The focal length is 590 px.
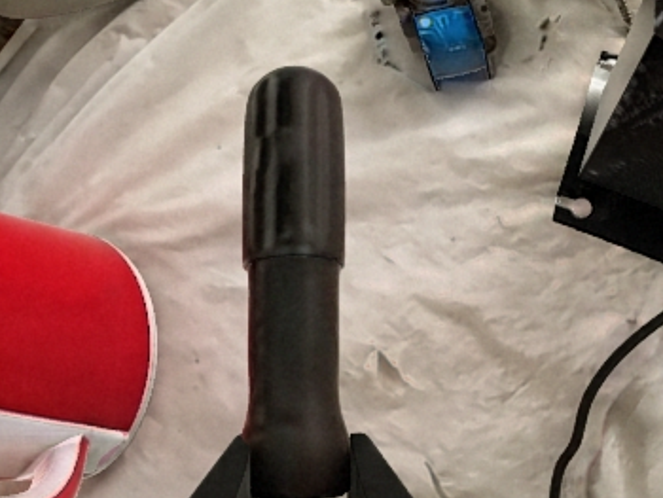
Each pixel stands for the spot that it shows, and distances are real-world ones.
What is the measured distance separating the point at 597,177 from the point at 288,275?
22.6 cm

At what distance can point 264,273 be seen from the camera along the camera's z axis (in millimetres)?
104

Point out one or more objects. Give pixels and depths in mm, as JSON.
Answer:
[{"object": "black handled screwdriver", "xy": [285, 328], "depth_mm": 100}, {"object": "black bracket assembly", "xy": [648, 124], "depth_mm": 215}]

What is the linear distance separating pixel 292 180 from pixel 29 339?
207 millimetres

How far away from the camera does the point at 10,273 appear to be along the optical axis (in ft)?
0.833

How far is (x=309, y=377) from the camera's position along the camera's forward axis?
99 millimetres

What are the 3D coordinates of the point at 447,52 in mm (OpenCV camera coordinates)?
(61, -104, 298)

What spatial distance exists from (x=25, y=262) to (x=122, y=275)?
0.076m

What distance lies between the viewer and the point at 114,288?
32.3 cm

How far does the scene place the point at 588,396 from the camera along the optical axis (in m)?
0.228

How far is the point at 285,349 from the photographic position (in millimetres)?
99

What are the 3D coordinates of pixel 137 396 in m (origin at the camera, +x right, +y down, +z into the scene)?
(-0.112, 0.084, 0.323)

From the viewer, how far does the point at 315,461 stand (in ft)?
0.305

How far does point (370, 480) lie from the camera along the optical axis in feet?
0.272
